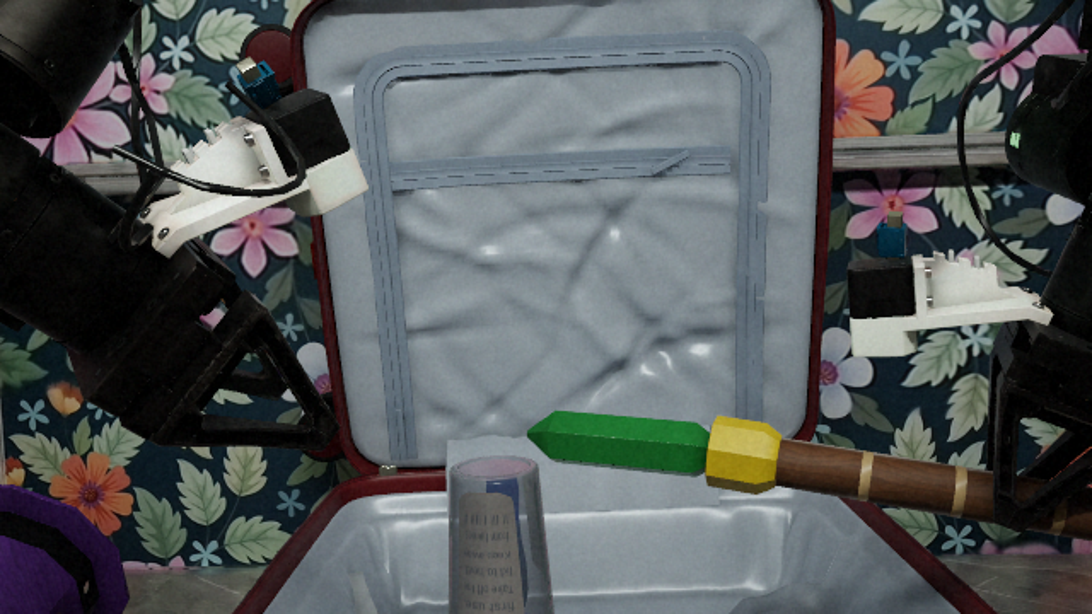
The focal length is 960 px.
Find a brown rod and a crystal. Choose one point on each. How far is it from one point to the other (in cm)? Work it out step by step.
Brown rod: pixel (729, 463), depth: about 50.9 cm
Crystal: pixel (584, 447), depth: about 54.1 cm
Gap across the image: about 7.5 cm
Depth gap = 54.1 - 50.9 = 3.2 cm
Straight-line distance = sqrt(gap across the image^2 + depth gap^2) = sqrt(7.5^2 + 3.2^2) = 8.2 cm
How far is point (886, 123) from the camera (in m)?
0.927
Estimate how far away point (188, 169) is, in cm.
38.7
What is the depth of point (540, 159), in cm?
78.3
